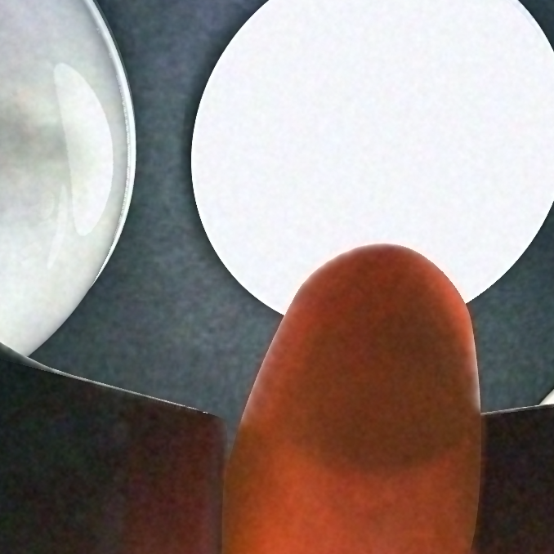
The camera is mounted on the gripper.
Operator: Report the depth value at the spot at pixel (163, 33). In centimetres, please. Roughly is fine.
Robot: 18 centimeters
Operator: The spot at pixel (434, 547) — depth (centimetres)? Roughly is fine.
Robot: 7 centimeters
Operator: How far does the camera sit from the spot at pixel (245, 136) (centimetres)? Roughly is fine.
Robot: 19 centimeters
